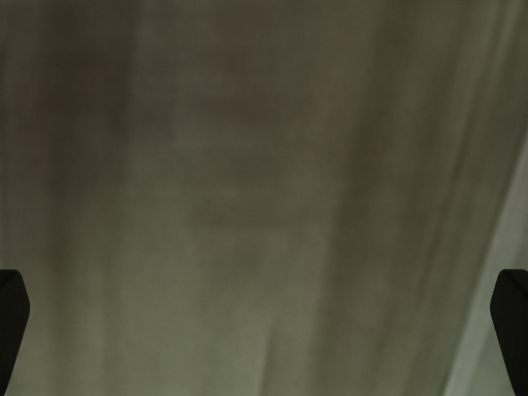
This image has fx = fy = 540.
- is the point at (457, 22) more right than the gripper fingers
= yes
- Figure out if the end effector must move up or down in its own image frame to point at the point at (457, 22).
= up
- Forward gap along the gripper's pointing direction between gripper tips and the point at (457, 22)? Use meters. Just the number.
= 0.060
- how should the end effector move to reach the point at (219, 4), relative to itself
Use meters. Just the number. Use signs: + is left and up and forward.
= [0.010, 0.040, 0.060]
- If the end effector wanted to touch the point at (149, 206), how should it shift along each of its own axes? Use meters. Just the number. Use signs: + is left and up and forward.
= [0.032, -0.013, 0.050]
